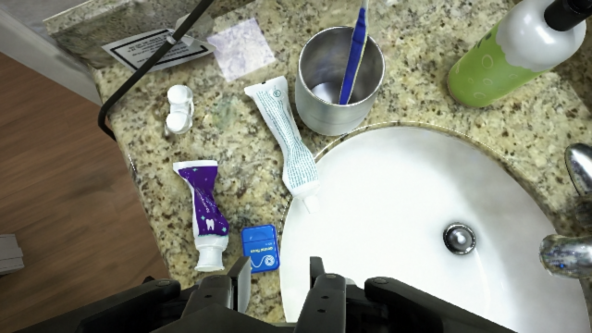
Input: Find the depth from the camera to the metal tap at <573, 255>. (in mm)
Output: 266 mm.
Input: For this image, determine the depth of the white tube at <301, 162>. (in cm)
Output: 32.8 cm.
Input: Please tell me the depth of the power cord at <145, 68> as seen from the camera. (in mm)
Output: 324 mm.
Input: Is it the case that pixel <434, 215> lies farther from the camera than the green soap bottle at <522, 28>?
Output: Yes.
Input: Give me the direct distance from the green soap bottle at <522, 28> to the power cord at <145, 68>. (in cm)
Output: 37.0 cm.
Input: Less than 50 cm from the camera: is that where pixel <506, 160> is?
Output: Yes.
